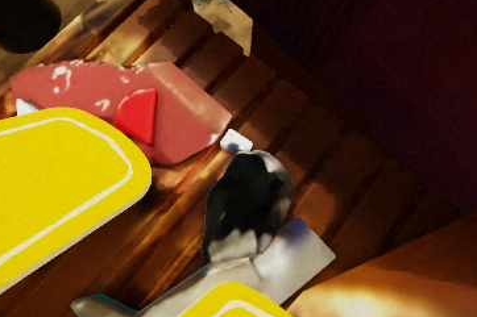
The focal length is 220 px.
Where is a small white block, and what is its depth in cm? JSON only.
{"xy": [245, 145], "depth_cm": 29.2}
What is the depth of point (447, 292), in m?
0.180
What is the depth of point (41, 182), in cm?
19.4
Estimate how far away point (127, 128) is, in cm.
28.6
